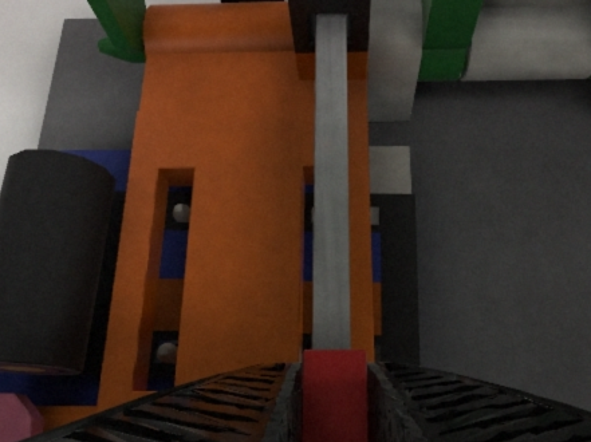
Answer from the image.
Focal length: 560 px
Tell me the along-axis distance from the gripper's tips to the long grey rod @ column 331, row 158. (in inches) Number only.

1.5

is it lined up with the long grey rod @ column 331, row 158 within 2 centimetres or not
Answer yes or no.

No.

